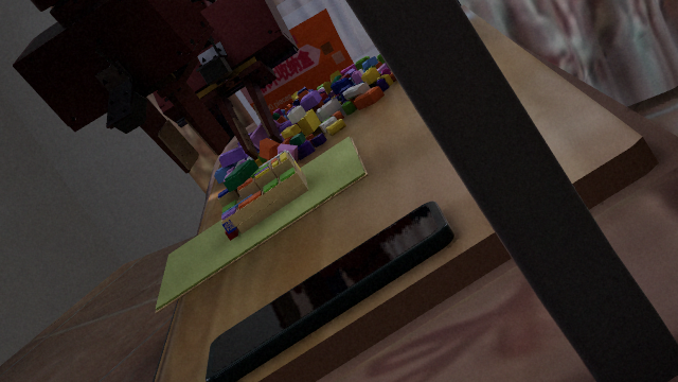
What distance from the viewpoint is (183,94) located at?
1205mm

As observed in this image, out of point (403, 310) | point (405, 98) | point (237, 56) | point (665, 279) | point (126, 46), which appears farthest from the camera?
point (237, 56)

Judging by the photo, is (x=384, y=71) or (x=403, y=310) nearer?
(x=403, y=310)

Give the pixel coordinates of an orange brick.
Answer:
[363,101]

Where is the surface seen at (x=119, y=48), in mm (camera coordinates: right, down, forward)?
(-168, -109, 1169)

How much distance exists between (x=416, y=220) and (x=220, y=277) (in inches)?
11.09

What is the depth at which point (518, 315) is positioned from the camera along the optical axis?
0.727m

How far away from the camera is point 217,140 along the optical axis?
1.220 m

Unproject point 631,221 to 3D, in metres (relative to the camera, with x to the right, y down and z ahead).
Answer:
(0.144, 0.015, 0.752)

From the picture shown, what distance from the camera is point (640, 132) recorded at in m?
0.883

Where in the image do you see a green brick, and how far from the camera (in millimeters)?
(245,169), 1257 millimeters

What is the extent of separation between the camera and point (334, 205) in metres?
1.125

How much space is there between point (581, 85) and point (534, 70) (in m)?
0.059

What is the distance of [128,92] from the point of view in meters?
1.174

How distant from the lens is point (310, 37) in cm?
178.8

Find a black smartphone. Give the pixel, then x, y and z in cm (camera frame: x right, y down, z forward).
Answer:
[359, 283], at (1.1, 5.1, 84.3)

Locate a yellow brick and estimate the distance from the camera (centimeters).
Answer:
[308,127], 144.3 centimeters

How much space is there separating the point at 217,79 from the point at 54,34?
0.929 feet

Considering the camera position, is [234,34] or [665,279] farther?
[234,34]

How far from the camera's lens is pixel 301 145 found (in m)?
1.391

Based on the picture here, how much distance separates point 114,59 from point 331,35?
63.2 cm
